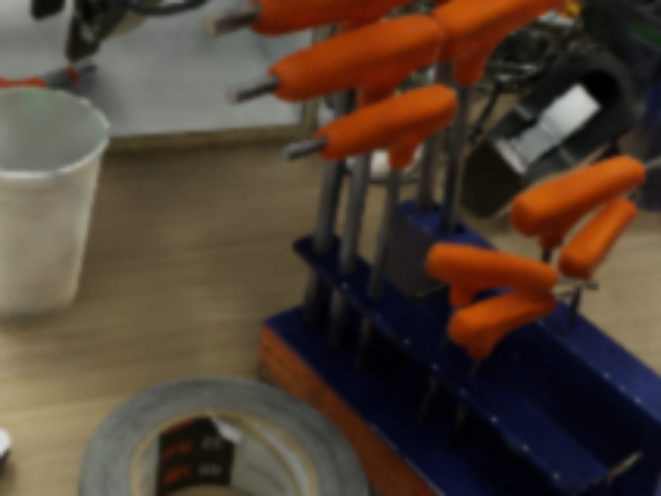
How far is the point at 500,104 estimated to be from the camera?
37.13 inches

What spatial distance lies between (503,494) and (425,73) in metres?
0.41

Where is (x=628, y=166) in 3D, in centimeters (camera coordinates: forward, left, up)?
(60.0, -13.9, 3.9)

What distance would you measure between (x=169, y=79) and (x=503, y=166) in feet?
0.84

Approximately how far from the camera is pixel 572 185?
1.914ft

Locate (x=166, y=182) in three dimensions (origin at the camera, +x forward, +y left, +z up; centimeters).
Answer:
(80.9, 10.7, 4.3)

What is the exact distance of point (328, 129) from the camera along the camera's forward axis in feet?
1.73

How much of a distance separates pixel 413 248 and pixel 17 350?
0.727 feet

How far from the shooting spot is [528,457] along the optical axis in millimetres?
550

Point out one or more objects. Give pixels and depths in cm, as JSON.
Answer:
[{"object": "white cup", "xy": [26, 157], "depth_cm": 69.7}, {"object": "black tape roll", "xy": [194, 438], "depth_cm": 59.3}]

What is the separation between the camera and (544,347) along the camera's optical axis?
0.62 m

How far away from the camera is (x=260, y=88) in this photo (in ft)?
1.67

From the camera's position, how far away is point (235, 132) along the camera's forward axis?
84.4 cm

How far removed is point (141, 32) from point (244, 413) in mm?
428

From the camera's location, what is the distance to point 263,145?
2.818 ft
